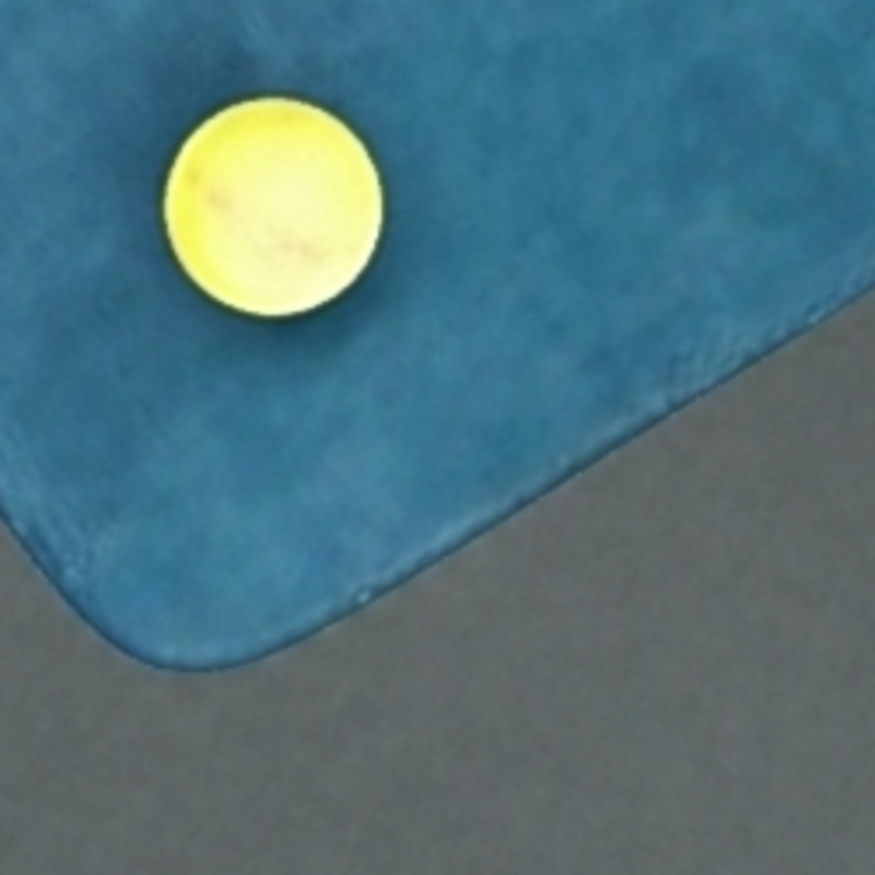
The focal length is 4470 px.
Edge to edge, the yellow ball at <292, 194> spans 6 centimetres.
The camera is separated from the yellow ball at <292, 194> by 128 centimetres.
